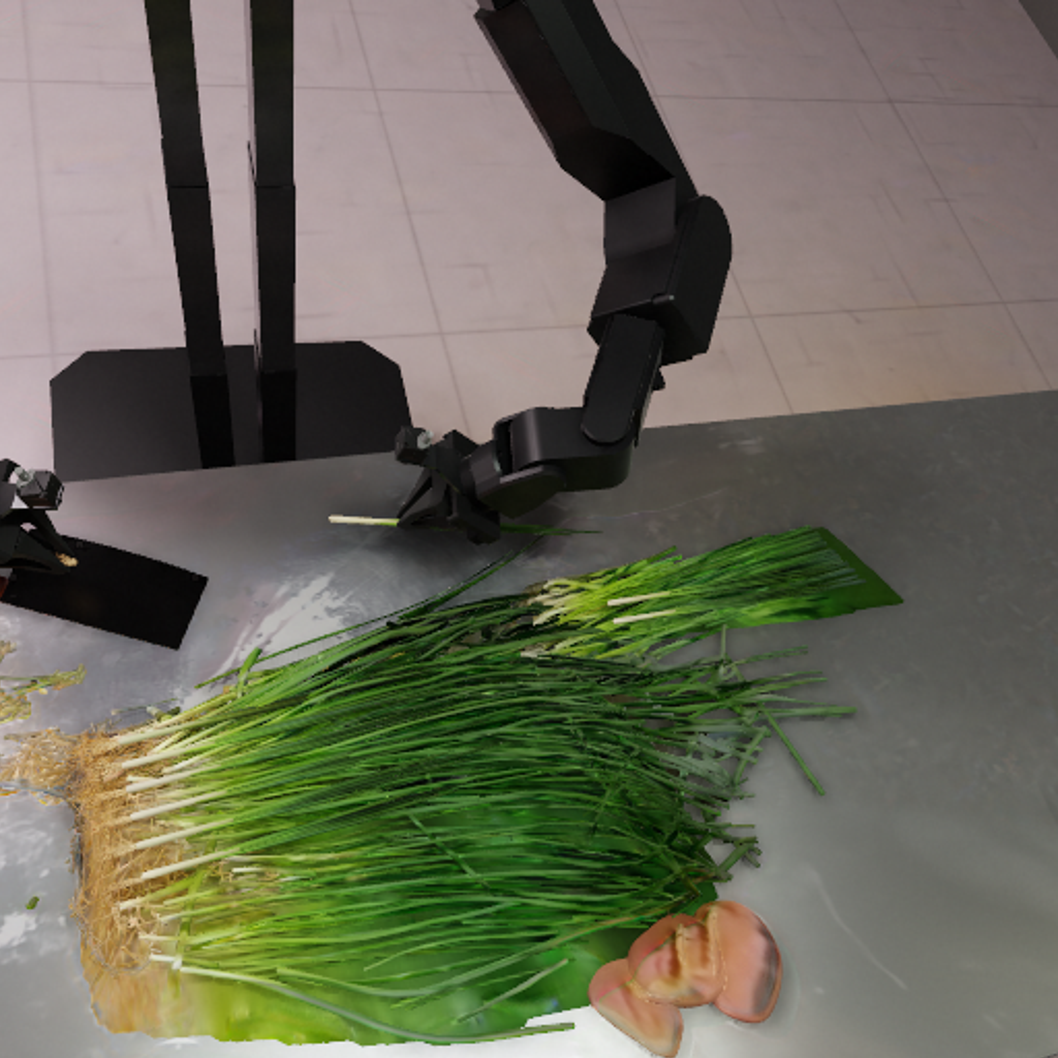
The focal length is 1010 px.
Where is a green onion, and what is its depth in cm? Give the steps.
Pixel: (337, 763)
Opposite edges: (130, 820), (394, 748)
Span in pixels = √((394 − 130)² + (820 − 748)²) = 274 px
Real span ≈ 22.0 cm
Distance from the camera = focal length × real span ÷ span in pixels = 1010 × 22.0 ÷ 274 = 81.1 cm
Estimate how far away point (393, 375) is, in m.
1.90
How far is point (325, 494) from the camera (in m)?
1.11
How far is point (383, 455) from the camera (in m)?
1.15
